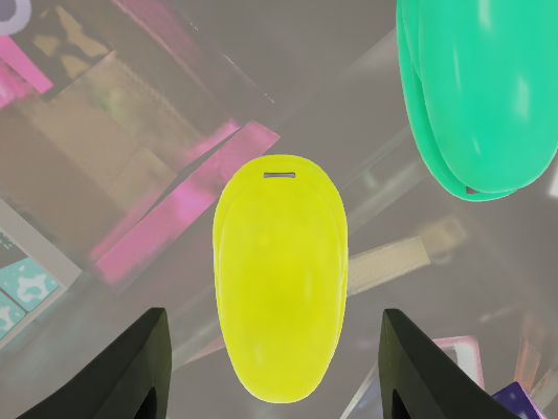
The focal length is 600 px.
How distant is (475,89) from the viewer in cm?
10.8

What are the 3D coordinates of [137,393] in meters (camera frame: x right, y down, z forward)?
(-0.022, 0.029, 0.093)

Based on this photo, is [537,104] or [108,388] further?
[537,104]

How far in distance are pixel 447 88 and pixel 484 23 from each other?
1.3cm

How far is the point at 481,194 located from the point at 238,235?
0.054 metres

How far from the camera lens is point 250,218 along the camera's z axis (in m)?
0.120

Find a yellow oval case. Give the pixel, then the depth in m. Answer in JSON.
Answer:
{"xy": [283, 206], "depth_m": 0.120}

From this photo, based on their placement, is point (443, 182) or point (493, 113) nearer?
point (493, 113)

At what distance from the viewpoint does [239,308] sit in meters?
0.123

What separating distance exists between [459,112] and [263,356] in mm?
63

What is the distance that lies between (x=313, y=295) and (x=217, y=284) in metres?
0.028

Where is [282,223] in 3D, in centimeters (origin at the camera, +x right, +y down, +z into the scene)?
(0.1, 0.3, 11.9)

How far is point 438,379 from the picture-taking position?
8.3 cm

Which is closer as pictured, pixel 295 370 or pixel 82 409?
pixel 82 409

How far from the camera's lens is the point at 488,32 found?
104mm

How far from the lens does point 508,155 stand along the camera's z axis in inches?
4.41

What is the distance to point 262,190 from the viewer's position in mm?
122

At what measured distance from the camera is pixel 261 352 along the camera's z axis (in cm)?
12.5
